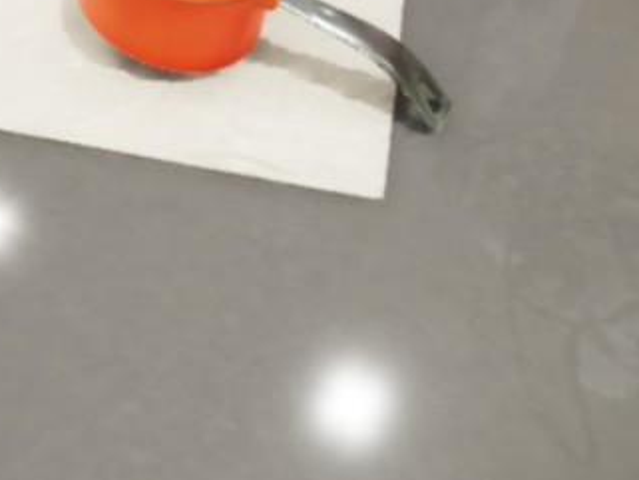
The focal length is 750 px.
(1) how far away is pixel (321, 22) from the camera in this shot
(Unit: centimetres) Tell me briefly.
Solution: Approximately 25.4 cm.
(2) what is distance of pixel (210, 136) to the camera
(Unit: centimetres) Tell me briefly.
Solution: Close to 25.2 cm.
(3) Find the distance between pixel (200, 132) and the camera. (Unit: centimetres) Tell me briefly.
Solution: About 25.3 cm.
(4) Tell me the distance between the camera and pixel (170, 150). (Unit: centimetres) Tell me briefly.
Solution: Somewhere near 24.6 cm.
